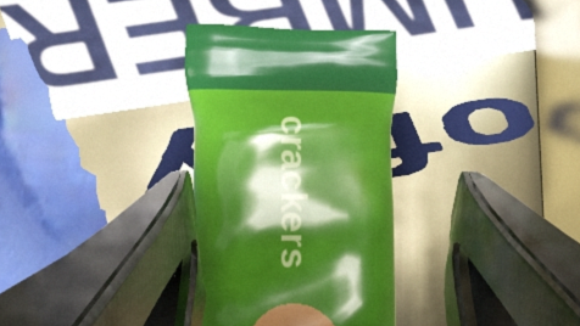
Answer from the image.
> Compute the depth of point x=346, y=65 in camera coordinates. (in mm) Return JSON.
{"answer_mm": 134}
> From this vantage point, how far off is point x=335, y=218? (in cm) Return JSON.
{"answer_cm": 12.1}
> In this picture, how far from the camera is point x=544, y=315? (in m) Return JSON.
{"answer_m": 0.069}
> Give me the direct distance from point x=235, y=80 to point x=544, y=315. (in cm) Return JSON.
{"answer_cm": 7.9}
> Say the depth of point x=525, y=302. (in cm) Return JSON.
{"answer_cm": 7.4}
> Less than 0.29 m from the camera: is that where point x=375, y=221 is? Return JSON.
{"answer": true}
